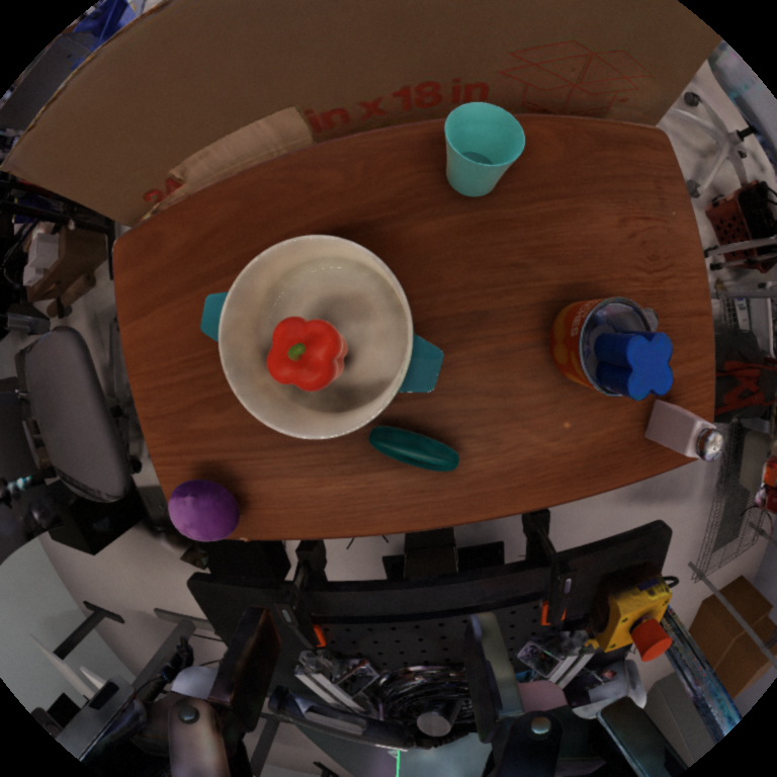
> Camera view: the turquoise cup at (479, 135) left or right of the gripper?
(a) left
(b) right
(b)
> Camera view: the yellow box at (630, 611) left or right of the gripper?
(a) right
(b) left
(a)
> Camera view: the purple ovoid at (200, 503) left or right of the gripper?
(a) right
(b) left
(b)
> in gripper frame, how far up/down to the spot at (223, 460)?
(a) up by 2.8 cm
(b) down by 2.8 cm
(b)
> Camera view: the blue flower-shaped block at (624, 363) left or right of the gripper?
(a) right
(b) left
(a)
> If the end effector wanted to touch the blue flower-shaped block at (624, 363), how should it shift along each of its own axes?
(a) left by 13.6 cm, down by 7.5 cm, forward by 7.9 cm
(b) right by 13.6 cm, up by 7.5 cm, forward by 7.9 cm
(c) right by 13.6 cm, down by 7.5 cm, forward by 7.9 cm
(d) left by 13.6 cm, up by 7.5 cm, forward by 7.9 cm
(b)
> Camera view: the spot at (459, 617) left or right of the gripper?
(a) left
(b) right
(b)
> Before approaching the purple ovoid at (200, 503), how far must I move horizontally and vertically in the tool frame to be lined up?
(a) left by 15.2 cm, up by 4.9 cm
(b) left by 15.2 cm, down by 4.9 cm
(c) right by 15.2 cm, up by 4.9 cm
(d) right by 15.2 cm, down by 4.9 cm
(b)
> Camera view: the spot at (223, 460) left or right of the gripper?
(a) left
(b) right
(a)
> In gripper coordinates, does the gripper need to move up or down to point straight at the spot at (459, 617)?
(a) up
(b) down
(b)
